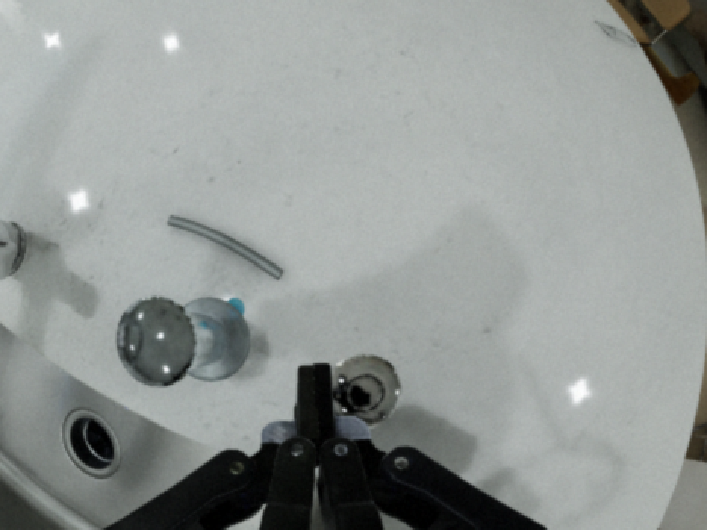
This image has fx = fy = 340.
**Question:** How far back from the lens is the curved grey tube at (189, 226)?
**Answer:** roughly 0.202 metres

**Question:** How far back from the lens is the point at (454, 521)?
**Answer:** roughly 0.075 metres

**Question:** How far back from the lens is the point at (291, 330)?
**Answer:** roughly 0.204 metres

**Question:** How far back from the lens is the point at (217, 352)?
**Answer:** roughly 0.167 metres

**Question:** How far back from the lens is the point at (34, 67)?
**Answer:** roughly 0.216 metres

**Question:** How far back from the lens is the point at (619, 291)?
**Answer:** roughly 0.242 metres

